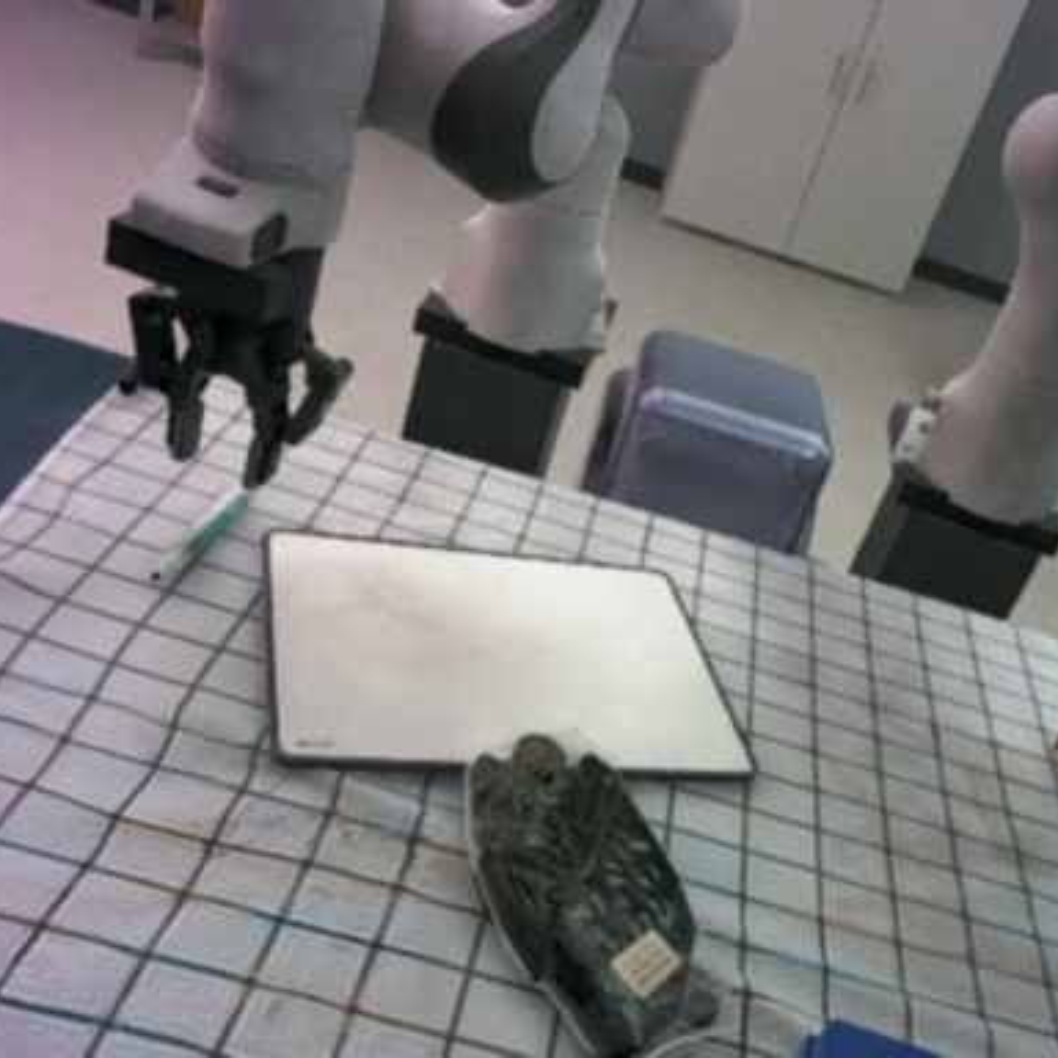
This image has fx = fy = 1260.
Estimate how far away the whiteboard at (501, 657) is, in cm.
84.1
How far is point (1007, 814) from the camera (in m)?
0.863
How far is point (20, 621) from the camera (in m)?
0.713
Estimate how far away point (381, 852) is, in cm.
65.6
